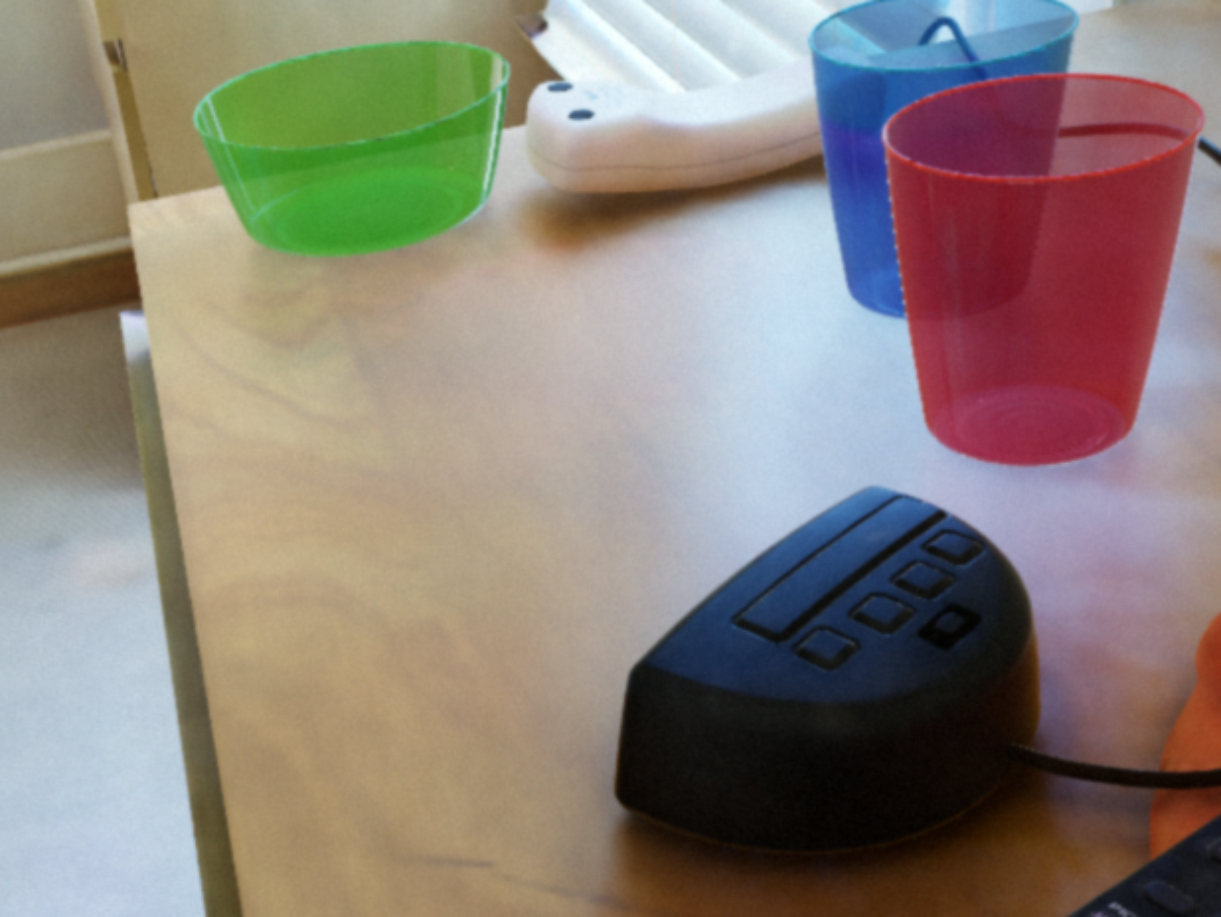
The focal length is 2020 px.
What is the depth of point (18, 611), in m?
2.116
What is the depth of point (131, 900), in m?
1.675
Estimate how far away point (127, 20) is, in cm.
199.4
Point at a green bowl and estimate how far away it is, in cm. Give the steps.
Location: (275, 137)
Endpoints: (217, 174), (501, 126)
Span in pixels = sqrt((501 - 217)^2 + (174 - 126)^2) = 288 px
Physical span ≈ 10.5 cm
Distance from the camera = focal length * physical span / span in pixels = 2020 * 10.5 / 288 = 73.6 cm
